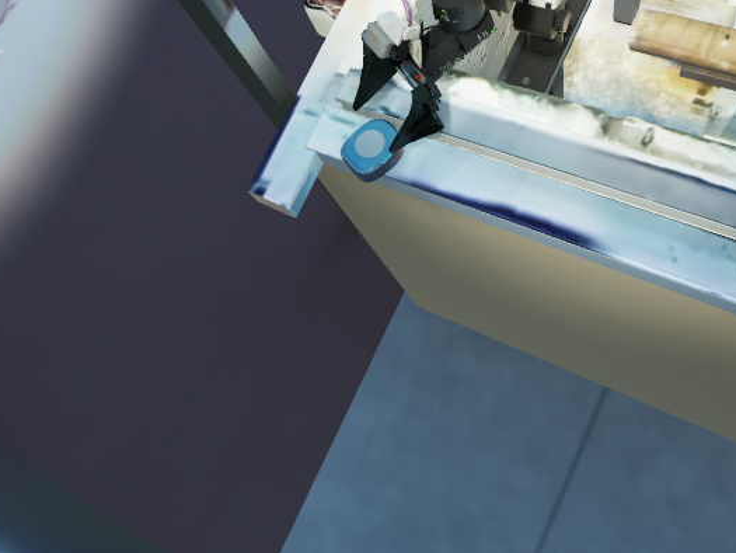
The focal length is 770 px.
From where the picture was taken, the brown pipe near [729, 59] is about 132cm away.
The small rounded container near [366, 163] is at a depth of 106cm.
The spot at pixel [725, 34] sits 132cm from the camera.
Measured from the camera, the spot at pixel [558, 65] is 138cm away.
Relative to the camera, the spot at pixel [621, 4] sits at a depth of 198cm.
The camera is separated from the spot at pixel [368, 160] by 107cm.
